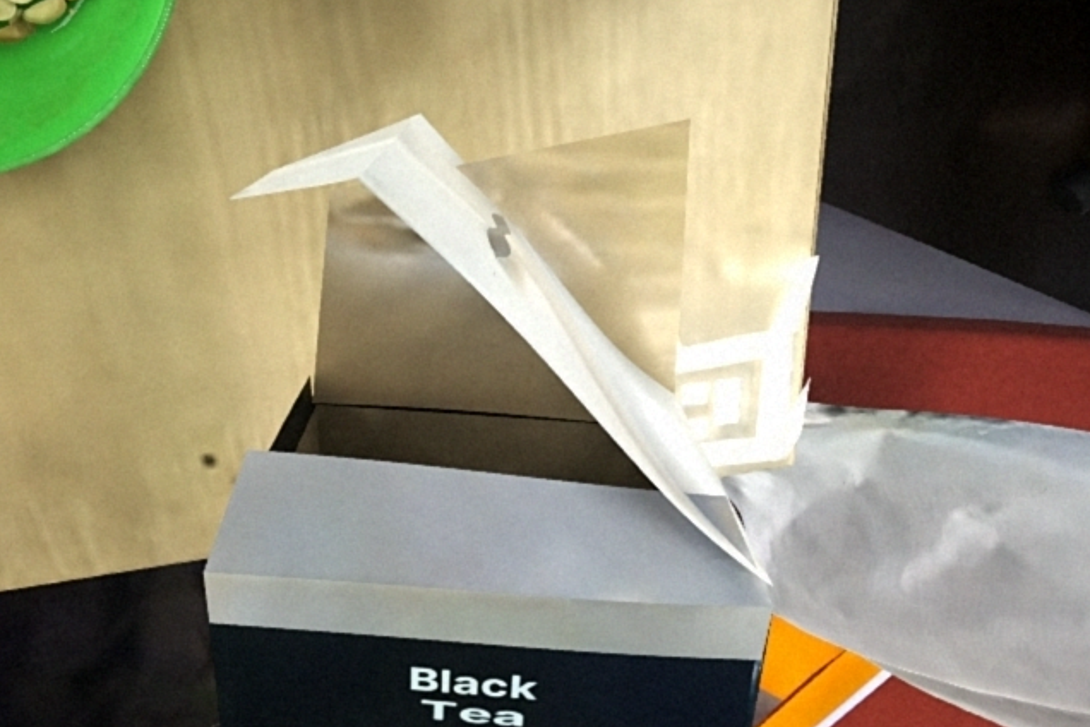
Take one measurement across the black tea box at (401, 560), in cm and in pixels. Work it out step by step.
Physical size ≈ 6.7 cm
Endpoints: (207, 560), (758, 560)
Size in pixels = 758 - 207 = 551 px
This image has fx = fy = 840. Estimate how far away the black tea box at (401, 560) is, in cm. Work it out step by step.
Distance from the camera = focal length * physical size / size in pixels = 840 * 6.7 / 551 = 10.2 cm
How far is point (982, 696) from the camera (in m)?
0.506
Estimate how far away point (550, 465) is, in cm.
16.4
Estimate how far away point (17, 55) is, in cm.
28.8
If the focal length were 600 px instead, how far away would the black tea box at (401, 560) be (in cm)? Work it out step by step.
Distance from the camera = focal length * physical size / size in pixels = 600 * 6.7 / 551 = 7.3 cm
